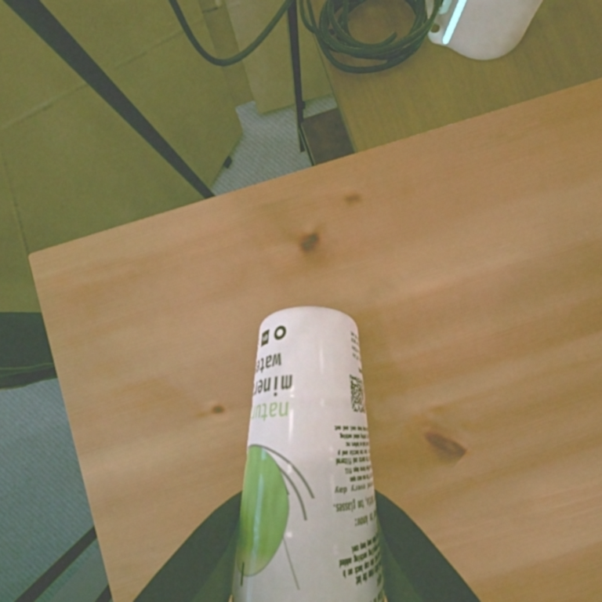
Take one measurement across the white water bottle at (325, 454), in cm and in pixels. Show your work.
True size ≈ 5.6 cm
Endpoints: (246, 454), (369, 454)
Apparent size = 369 − 246 = 123 px
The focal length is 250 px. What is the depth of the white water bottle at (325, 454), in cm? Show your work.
Depth = focal length × true size / apparent size = 250 × 5.6 / 123 = 11.4 cm
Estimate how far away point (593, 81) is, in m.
0.22
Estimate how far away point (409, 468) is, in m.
0.21
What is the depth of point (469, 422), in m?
0.21
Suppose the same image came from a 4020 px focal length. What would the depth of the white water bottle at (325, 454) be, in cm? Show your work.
Depth = focal length × true size / apparent size = 4020 × 5.6 / 123 = 183.0 cm
